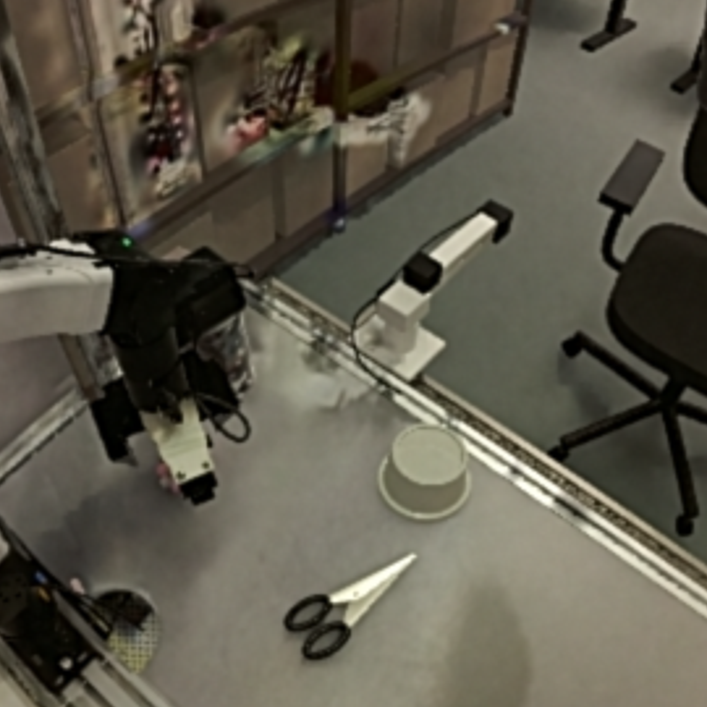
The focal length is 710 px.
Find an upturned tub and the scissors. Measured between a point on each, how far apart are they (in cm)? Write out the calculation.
Upturned tub: at (417, 493), depth ≈ 74.2 cm
Scissors: at (357, 606), depth ≈ 71.8 cm
Offset across the image ≈ 13.0 cm
Depth offset = 74.2 - 71.8 = 2.4 cm
Total distance = √(offset across the image² + depth offset²) = √(13.0² + 2.4²) = 13.2 cm
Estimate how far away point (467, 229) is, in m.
0.89
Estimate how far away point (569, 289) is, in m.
2.09
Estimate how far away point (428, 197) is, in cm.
228.4
